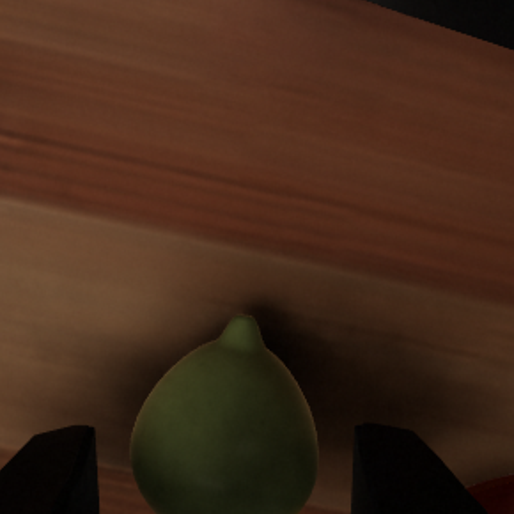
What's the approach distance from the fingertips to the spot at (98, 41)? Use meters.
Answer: 0.016 meters.
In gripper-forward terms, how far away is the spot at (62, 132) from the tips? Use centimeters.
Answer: 1.6 centimeters.
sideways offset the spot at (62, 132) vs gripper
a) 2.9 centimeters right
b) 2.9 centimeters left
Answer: b) 2.9 centimeters left
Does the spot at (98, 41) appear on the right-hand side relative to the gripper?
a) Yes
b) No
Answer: b) No
